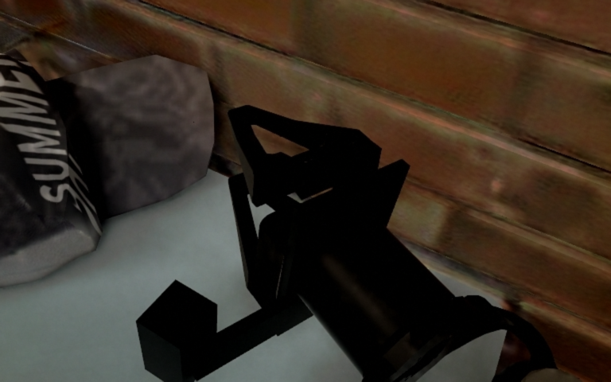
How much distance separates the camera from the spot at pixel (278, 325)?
232 mm
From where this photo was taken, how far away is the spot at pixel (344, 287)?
225 mm
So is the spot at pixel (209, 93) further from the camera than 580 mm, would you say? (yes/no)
No
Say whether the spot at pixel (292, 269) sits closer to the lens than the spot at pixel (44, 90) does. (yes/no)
Yes
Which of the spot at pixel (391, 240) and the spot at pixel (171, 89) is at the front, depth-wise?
The spot at pixel (391, 240)
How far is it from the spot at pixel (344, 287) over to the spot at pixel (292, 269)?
27 mm
